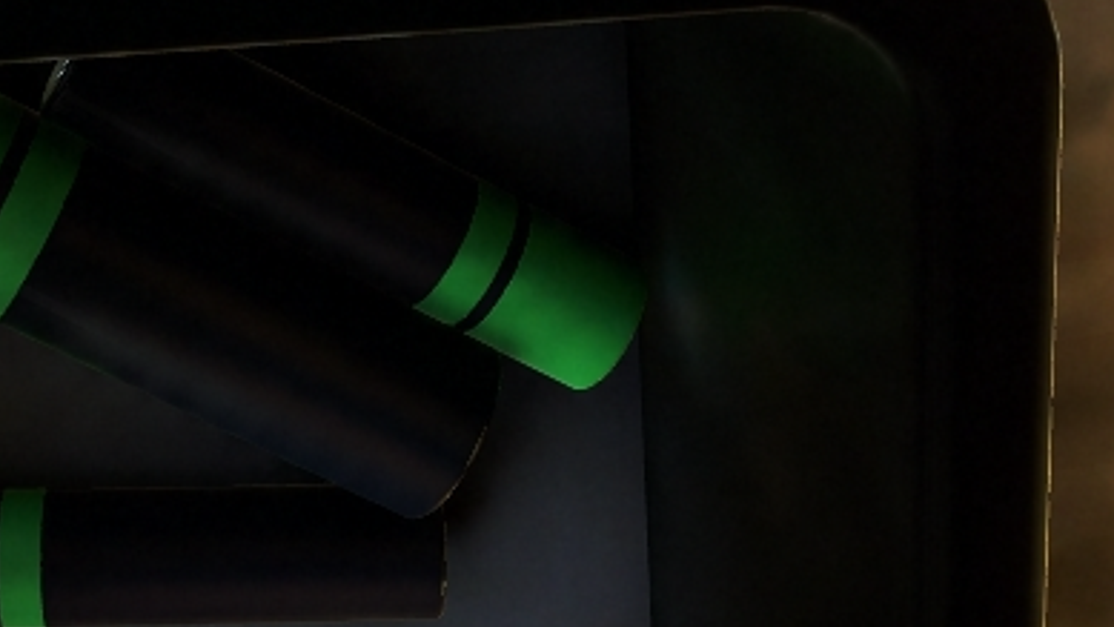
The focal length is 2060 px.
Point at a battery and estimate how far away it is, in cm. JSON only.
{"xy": [302, 559], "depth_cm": 14.9}
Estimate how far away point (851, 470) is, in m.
0.118
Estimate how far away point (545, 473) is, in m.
0.158
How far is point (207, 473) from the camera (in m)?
0.157
